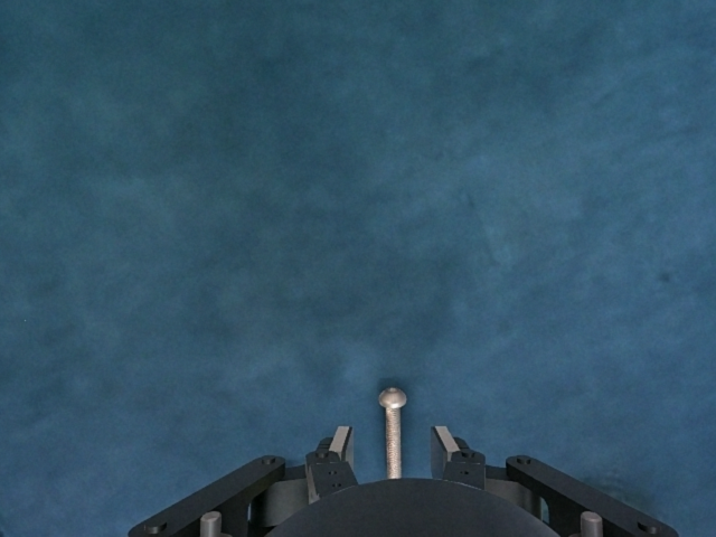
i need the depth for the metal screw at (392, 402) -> ~22.6 cm
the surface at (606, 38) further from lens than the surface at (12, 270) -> no
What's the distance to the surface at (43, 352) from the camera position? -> ~25.2 cm
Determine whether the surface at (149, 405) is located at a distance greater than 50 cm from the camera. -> no
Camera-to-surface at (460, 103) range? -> ~22.0 cm
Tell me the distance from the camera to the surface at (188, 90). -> ~22.9 cm
